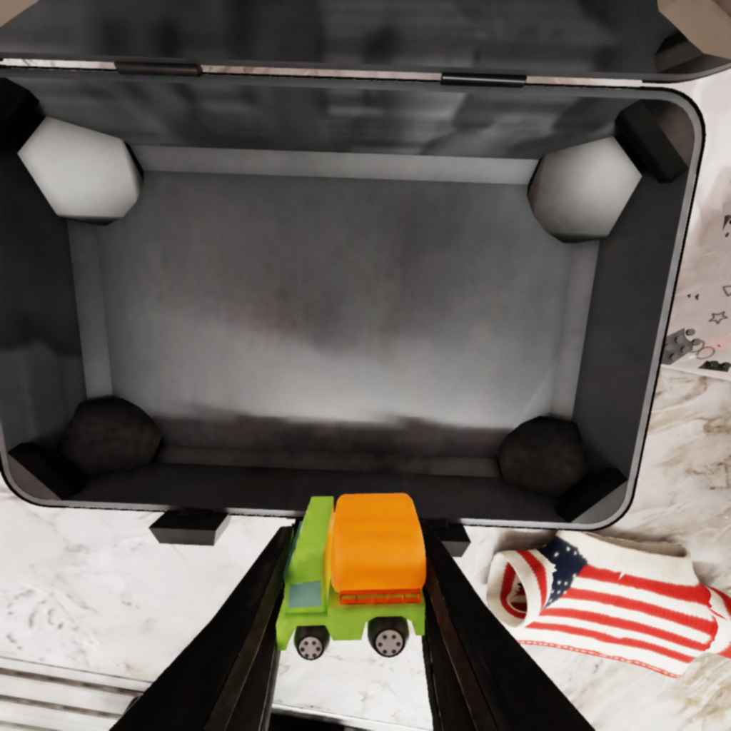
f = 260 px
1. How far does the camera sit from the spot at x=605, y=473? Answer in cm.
roughly 14.8 cm
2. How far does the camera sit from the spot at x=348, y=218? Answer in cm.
roughly 17.1 cm
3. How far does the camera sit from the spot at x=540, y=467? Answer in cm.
roughly 17.4 cm
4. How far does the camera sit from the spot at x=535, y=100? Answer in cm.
roughly 11.7 cm
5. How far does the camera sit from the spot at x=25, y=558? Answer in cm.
roughly 21.7 cm
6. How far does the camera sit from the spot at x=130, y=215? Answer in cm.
roughly 17.2 cm
